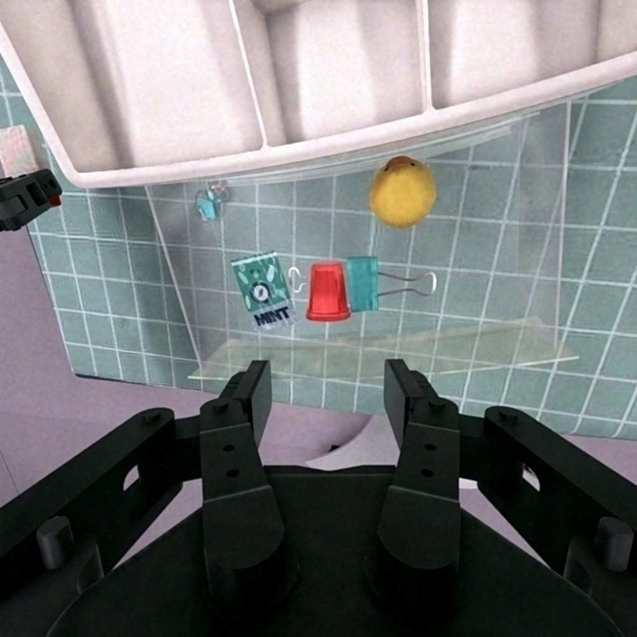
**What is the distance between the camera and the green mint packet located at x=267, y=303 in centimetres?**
25.0

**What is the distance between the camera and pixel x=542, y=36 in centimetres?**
13.1

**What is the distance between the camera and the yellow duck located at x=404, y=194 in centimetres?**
18.6

